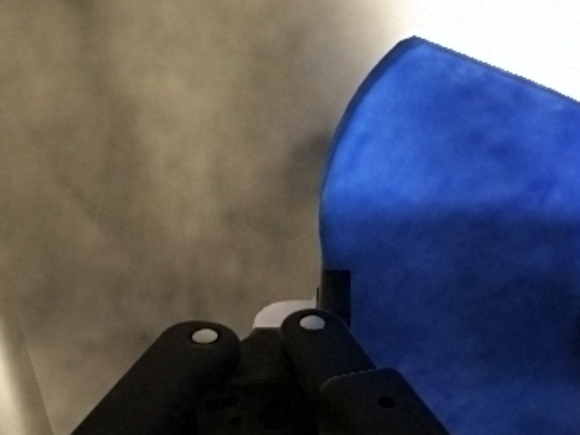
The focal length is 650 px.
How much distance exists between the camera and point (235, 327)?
286mm

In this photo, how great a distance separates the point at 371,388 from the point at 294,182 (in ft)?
0.552

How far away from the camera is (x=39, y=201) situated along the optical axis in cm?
26.7

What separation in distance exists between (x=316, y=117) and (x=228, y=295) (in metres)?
0.086

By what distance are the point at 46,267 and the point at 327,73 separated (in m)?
0.140

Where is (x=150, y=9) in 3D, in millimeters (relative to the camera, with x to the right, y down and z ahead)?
(-50, -75, 234)

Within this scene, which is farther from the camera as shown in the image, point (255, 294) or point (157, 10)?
point (255, 294)

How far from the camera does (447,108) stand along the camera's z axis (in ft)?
0.423

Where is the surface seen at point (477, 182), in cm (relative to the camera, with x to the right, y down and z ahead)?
(3.9, -0.7, 13.4)

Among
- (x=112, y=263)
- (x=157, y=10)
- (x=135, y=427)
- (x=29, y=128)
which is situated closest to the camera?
(x=135, y=427)

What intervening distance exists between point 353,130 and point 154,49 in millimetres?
133

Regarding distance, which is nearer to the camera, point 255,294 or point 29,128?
point 29,128

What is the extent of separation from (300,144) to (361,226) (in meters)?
0.115

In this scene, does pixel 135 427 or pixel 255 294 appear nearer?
pixel 135 427

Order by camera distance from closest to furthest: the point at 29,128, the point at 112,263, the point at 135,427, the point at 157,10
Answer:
1. the point at 135,427
2. the point at 157,10
3. the point at 29,128
4. the point at 112,263

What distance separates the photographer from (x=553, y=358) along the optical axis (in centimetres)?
14.8

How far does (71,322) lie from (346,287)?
0.605 ft

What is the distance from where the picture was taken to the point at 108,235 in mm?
273

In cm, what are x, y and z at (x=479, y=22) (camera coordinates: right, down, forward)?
(6.8, -7.0, 22.7)

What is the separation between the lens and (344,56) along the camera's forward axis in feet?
0.773

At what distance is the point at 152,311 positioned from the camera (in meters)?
0.286

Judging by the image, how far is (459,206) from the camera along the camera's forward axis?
13.6 cm

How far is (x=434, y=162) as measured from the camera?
0.133 metres
